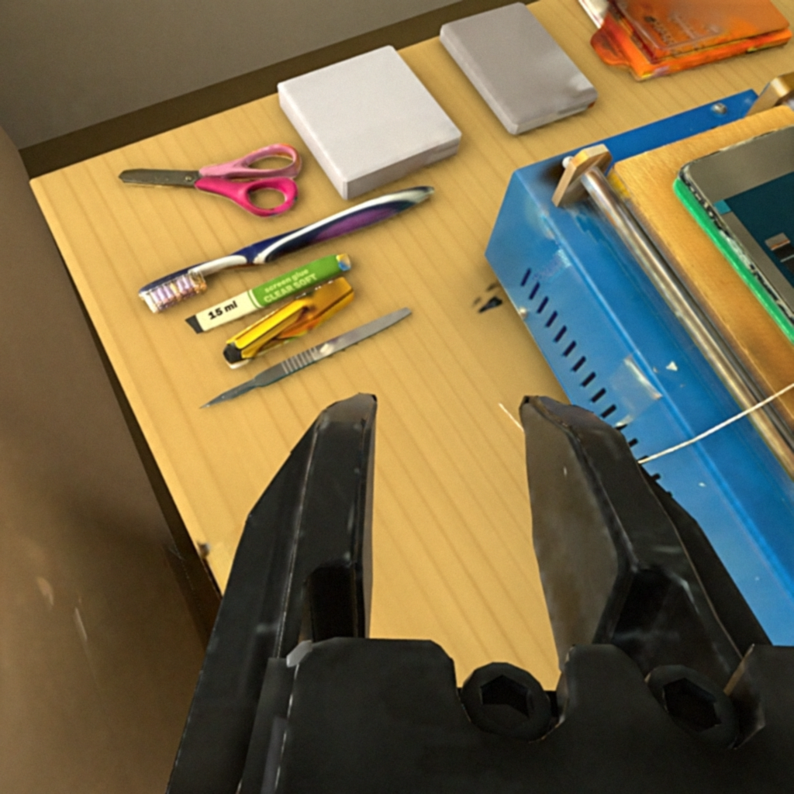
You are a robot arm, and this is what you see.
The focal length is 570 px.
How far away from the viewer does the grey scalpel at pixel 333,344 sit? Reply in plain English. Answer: The grey scalpel at pixel 333,344 sits about 34.2 cm away.
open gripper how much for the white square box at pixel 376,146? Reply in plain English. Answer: The white square box at pixel 376,146: about 9.4 cm.
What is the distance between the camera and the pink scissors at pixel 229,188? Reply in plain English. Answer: The pink scissors at pixel 229,188 sits about 37.3 cm away.
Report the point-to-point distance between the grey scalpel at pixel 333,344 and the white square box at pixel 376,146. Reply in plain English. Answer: Just about 14.2 cm.
